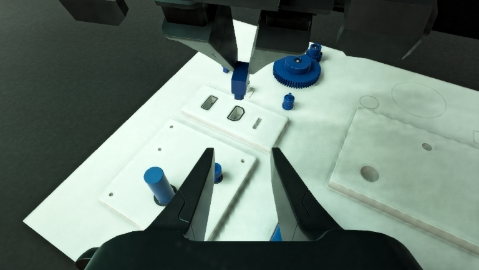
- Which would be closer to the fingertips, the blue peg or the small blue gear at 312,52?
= blue peg
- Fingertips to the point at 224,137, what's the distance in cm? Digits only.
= 14.3
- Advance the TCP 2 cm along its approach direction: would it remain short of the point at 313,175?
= yes
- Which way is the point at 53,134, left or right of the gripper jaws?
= left
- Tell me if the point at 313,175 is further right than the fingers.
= yes
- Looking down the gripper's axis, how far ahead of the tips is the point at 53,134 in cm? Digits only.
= 12.1
